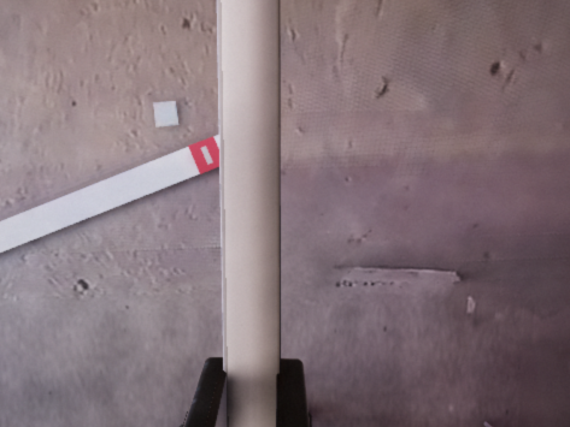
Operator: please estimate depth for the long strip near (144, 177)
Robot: Close to 92.2cm.
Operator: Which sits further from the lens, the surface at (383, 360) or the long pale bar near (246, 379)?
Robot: I'd go with the surface at (383, 360).
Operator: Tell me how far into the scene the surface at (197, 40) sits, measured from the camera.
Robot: About 90.0cm.
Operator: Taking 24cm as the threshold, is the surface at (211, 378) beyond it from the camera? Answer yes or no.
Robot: no
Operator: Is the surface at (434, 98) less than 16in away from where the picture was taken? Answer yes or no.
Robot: no
